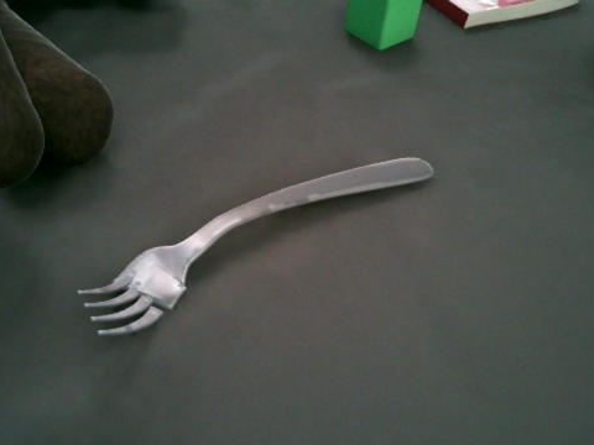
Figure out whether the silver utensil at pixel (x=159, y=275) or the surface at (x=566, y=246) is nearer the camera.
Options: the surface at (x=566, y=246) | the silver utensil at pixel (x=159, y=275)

the silver utensil at pixel (x=159, y=275)

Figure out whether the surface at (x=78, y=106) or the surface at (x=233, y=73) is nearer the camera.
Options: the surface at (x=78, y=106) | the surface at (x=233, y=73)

the surface at (x=78, y=106)

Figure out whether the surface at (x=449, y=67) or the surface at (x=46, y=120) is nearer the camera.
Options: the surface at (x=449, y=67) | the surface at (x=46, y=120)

the surface at (x=46, y=120)

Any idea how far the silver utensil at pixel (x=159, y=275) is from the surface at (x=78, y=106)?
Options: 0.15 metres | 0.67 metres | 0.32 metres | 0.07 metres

0.07 metres

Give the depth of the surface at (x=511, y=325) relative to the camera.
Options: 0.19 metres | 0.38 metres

0.19 metres

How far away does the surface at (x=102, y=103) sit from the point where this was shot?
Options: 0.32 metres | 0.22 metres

0.22 metres

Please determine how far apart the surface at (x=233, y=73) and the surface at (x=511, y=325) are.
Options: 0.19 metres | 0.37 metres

0.19 metres

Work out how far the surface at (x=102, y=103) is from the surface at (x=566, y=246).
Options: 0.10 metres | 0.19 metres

0.19 metres

